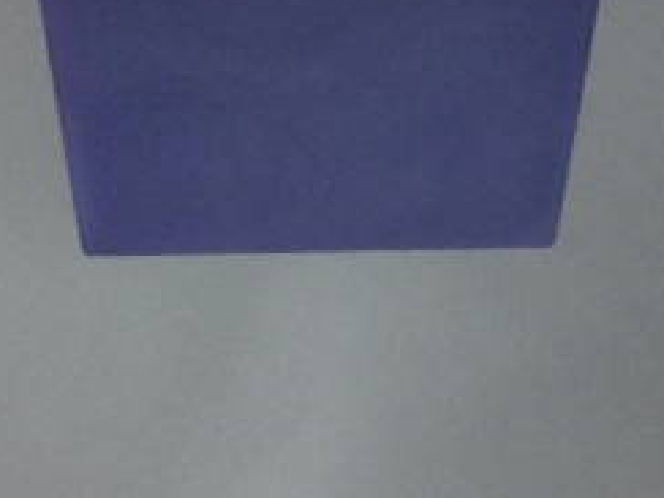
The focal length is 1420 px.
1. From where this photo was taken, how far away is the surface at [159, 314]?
279 mm.
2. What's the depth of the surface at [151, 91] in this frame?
155 mm.
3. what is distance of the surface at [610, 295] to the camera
280 mm.
